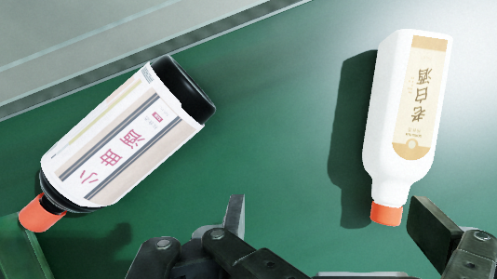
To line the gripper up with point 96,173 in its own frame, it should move 6.9 inches to the left and 0.6 inches down.
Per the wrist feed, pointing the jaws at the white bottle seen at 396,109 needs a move up.
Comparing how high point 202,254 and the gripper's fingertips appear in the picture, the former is lower.
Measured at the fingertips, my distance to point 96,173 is 7.7 inches.
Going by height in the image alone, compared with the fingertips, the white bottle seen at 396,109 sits higher.
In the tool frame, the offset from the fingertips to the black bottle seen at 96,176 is 6.9 inches to the left, 0.7 inches down and 3.3 inches forward.
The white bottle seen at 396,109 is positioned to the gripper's right.
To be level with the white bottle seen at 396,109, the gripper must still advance 4.4 inches.
